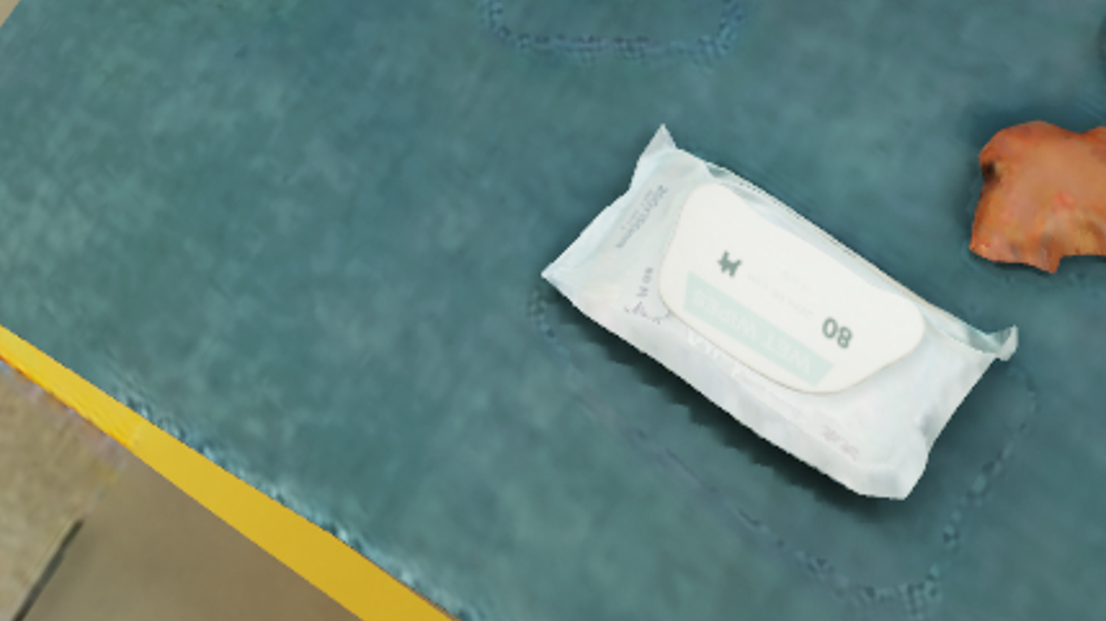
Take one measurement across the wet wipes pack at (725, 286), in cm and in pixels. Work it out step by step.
Physical size ≈ 18.9 cm
Edge pixels: (602, 214), (948, 418)
Apparent size = √((948 - 602)² + (418 - 214)²) = 402 px
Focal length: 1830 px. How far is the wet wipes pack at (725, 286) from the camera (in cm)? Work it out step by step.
Distance from the camera = focal length · physical size / apparent size = 1830 · 18.9 / 402 = 86.0 cm
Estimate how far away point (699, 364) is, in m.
0.87
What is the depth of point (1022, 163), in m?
0.92
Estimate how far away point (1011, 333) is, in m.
0.87
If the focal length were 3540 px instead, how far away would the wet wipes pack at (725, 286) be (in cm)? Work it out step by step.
Distance from the camera = focal length · physical size / apparent size = 3540 · 18.9 / 402 = 166.4 cm
